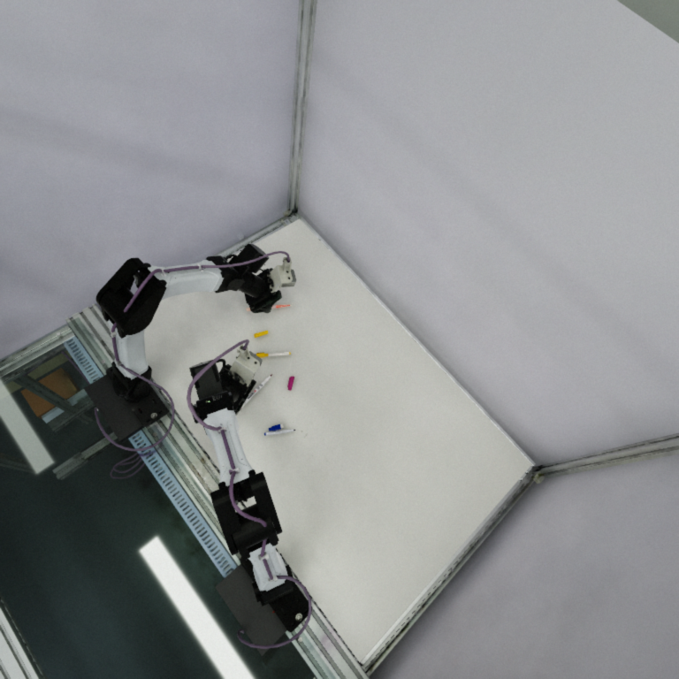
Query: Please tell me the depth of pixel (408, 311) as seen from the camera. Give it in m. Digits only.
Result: 1.358
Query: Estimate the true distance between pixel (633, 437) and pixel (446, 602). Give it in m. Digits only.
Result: 0.608
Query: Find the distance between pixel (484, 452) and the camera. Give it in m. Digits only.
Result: 1.236
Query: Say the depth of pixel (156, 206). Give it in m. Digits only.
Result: 1.114
